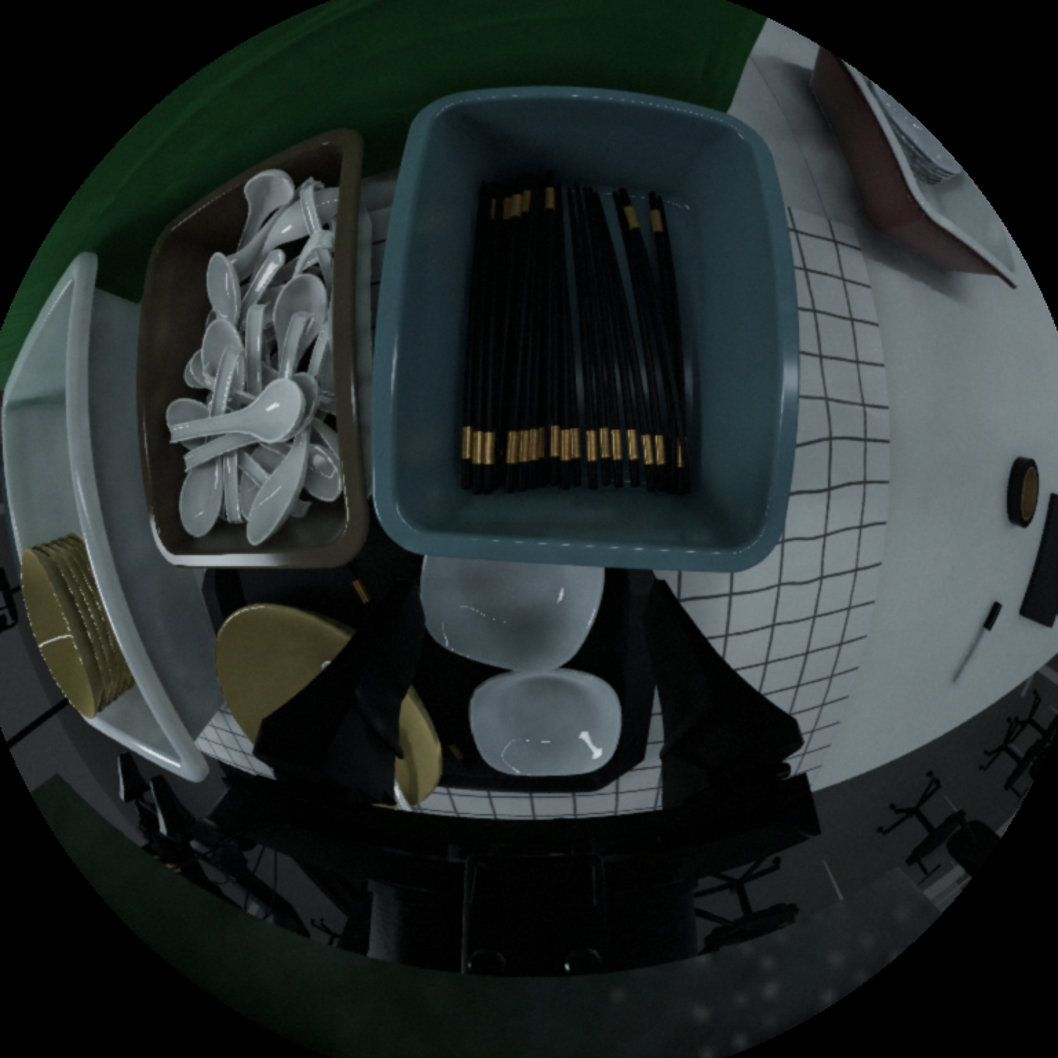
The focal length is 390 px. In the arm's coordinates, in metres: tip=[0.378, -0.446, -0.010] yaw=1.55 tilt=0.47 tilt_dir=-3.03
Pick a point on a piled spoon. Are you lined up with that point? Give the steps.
Piled spoon: at (287, 477)
Spot straight below the gripper: (539, 544)
Gap right in the image ≈ -0.176 m
Gap up in the image ≈ 0.033 m
Image right, in the arm's axes = (cos(yaw), sin(yaw)) = (cos(1.55), sin(1.55)) = (0.021, 1.000)
Image up, in the arm's axes = (-sin(yaw), cos(yaw)) = (-1.000, 0.021)
Move = gap right · image right + gap up · image up = -0.176 · (0.021, 1.000) + 0.033 · (-1.000, 0.021) = (-0.037, -0.175) m
Target = tip + move = (0.378, -0.446) + (-0.037, -0.175) = (0.341, -0.621) m
Length of the move = √((-0.037)² + (-0.175)²) = 0.179 m
Lined up (within 0.02 m)? 0.179 ≥ 0.02, so no
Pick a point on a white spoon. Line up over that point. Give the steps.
White spoon: at (254, 419)
Spot straight below the gripper: (539, 544)
Gap right in the image ≈ -0.195 m
Gap up in the image ≈ 0.076 m
Image right, in the arm's axes = (cos(yaw), sin(yaw)) = (cos(1.55), sin(1.55)) = (0.021, 1.000)
Image up, in the arm's axes = (-sin(yaw), cos(yaw)) = (-1.000, 0.021)
Move = gap right · image right + gap up · image up = -0.195 · (0.021, 1.000) + 0.076 · (-1.000, 0.021) = (-0.080, -0.193) m
Target = tip + move = (0.378, -0.446) + (-0.080, -0.193) = (0.298, -0.639) m
Length of the move = √((-0.080)² + (-0.193)²) = 0.209 m
Lined up already (within 0.02 m)? 0.209 ≥ 0.02, so no
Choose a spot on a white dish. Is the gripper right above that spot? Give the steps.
White dish: at (557, 718)
Spot straight below the gripper: (539, 544)
Gap right in the image ≈ 0.014 m
Gap up in the image ≈ -0.183 m
Image right, in the arm's axes = (cos(yaw), sin(yaw)) = (cos(1.55), sin(1.55)) = (0.021, 1.000)
Image up, in the arm's axes = (-sin(yaw), cos(yaw)) = (-1.000, 0.021)
Move = gap right · image right + gap up · image up = 0.014 · (0.021, 1.000) + (-0.183) · (-1.000, 0.021) = (0.183, 0.010) m
Target = tip + move = (0.378, -0.446) + (0.183, 0.010) = (0.561, -0.436) m
Length of the move = √(0.183² + 0.010²) = 0.183 m
Lined up (within 0.02 m)? 0.183 ≥ 0.02, so no
